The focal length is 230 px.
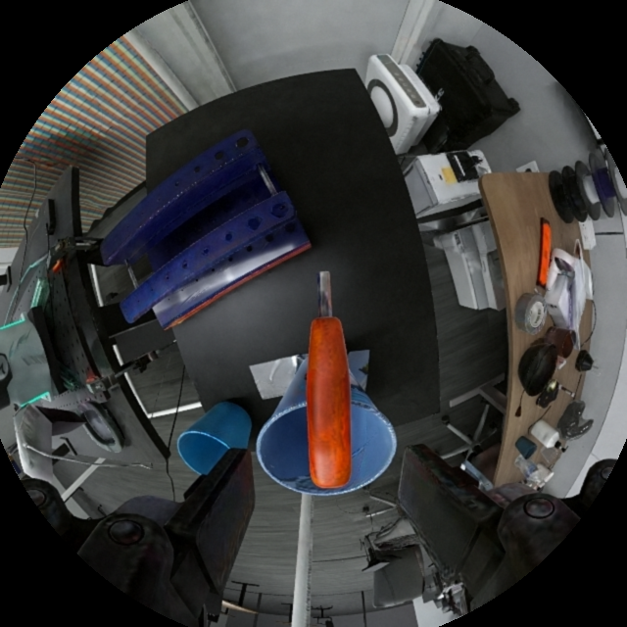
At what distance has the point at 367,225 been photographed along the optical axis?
232 mm

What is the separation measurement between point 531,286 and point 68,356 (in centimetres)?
113.3

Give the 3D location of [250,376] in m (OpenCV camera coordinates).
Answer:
(-0.076, 0.076, 0.265)

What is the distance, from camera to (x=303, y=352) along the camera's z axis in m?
0.258

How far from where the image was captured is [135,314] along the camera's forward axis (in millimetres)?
173

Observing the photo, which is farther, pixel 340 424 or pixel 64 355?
pixel 64 355

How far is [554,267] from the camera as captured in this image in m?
0.412

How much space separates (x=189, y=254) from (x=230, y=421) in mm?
180

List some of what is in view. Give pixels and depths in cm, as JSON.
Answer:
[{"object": "black bowl", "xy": [536, 364], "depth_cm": 50.6}, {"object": "plastic bag", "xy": [576, 301], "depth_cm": 39.2}, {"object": "blue metal rack", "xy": [216, 253], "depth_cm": 16.2}, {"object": "chair", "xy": [403, 534], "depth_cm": 100.6}]

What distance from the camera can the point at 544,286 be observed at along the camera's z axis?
1.482 ft

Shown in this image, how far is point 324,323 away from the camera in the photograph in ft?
0.292

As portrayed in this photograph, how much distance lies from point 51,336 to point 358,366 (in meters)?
0.578

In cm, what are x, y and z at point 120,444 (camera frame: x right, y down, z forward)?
(-34.9, 23.7, 27.1)

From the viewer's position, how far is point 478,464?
90.1 cm

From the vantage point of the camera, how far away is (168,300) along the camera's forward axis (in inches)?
8.59

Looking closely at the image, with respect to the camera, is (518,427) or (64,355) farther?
(518,427)

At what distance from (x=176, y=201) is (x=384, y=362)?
26.9 centimetres

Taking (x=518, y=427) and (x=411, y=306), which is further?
(x=518, y=427)
